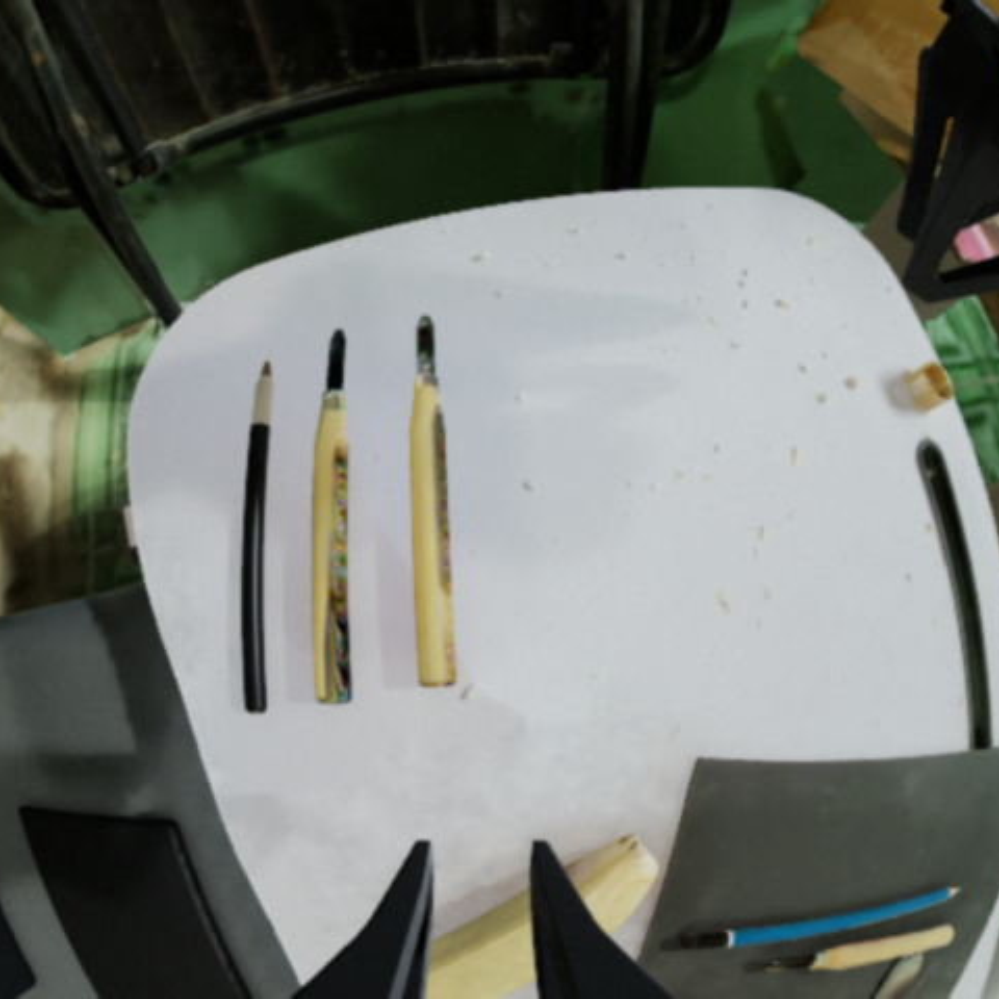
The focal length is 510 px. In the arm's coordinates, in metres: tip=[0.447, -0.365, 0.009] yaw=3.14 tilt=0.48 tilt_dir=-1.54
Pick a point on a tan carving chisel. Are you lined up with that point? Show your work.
Tan carving chisel: at (329, 569)
Where the gripper would land: (484, 778)
Error right in the image: about -0.050 m
Error up in the image: about 0.073 m
Image right, in the arm's axes = (cos(yaw), sin(yaw)) = (cos(3.14), sin(3.14)) = (-1.000, 0.002)
Image up, in the arm's axes = (-sin(yaw), cos(yaw)) = (-0.002, -1.000)
Move = error right * image right + error up * image up = -0.050 * (-1.000, 0.002) + 0.073 * (-0.002, -1.000) = (0.050, -0.073) m
New position = tip + move = (0.447, -0.365) + (0.050, -0.073) = (0.497, -0.438) m
Distance to move = sqrt(0.050^2 + (-0.073)^2) = 0.088 m
Lined up (within 0.02 m)? 0.088 >= 0.02, so no
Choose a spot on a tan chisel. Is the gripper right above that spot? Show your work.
Tan chisel: at (425, 506)
Where the gripper would land: (484, 778)
Error right in the image: about -0.018 m
Error up in the image: about 0.093 m
Image right, in the arm's axes = (cos(yaw), sin(yaw)) = (cos(3.14), sin(3.14)) = (-1.000, 0.002)
Image up, in the arm's axes = (-sin(yaw), cos(yaw)) = (-0.002, -1.000)
Move = error right * image right + error up * image up = -0.018 * (-1.000, 0.002) + 0.093 * (-0.002, -1.000) = (0.018, -0.093) m
New position = tip + move = (0.447, -0.365) + (0.018, -0.093) = (0.465, -0.458) m
Distance to move = sqrt(0.018^2 + (-0.093)^2) = 0.095 m
Lined up (within 0.02 m)? 0.095 >= 0.02, so no
